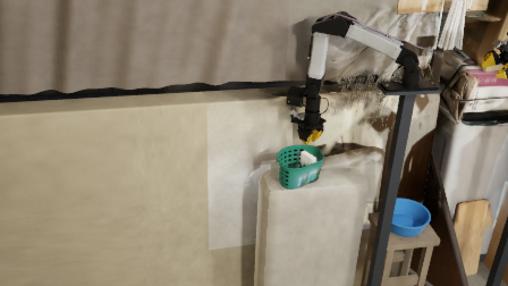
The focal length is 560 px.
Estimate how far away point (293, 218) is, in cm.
226.6
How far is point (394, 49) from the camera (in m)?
1.921
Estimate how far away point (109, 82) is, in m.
2.021
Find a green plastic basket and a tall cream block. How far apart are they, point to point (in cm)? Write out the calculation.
Green plastic basket: at (297, 173), depth: about 213.6 cm
Tall cream block: at (313, 243), depth: about 235.8 cm
Offset across the image: about 31.9 cm
Depth offset = 235.8 - 213.6 = 22.2 cm
Total distance = sqrt(offset across the image^2 + depth offset^2) = sqrt(31.9^2 + 22.2^2) = 38.9 cm
